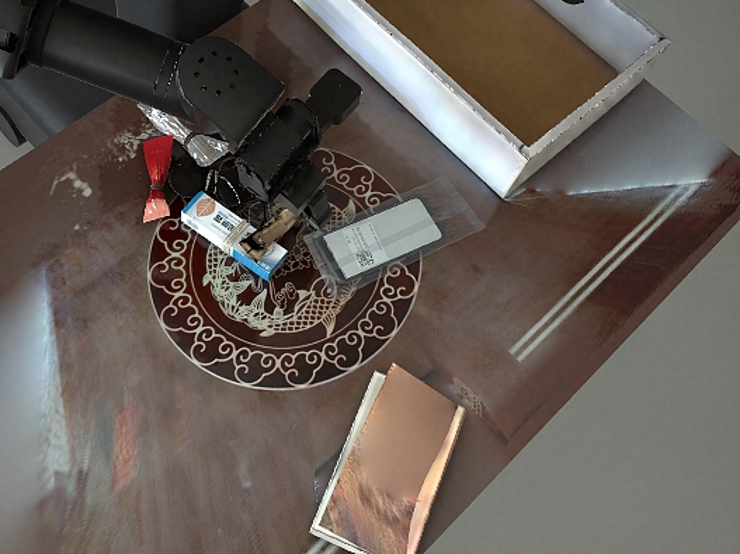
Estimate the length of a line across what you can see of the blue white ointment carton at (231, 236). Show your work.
Actual span ~ 5.1 cm
Edge pixels: (222, 250), (244, 220)
Span in pixels = sqrt((244 - 222)**2 + (250 - 220)**2) = 37 px
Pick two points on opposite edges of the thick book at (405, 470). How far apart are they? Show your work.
Actual span ~ 12.3 cm
Edge pixels: (344, 446), (439, 484)
Span in pixels = sqrt((439 - 344)**2 + (484 - 446)**2) = 102 px
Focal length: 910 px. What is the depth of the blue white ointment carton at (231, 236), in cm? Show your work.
Distance = focal length * actual span / span in pixels = 910 * 5.1 / 37 = 125.4 cm
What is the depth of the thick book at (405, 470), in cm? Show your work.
Distance = focal length * actual span / span in pixels = 910 * 12.3 / 102 = 109.7 cm
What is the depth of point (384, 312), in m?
1.22
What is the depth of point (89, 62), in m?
0.92
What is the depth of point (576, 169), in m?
1.35
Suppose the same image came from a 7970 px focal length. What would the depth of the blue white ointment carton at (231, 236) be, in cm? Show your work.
Distance = focal length * actual span / span in pixels = 7970 * 5.1 / 37 = 1098.6 cm
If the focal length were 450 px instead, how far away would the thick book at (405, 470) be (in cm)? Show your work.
Distance = focal length * actual span / span in pixels = 450 * 12.3 / 102 = 54.3 cm
